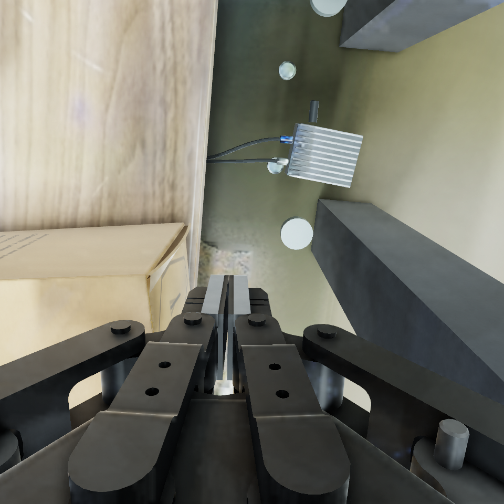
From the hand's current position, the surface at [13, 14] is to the left.
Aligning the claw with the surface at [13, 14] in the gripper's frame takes 102 mm to the left and 114 mm up.
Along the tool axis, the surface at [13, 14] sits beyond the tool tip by 82 mm.
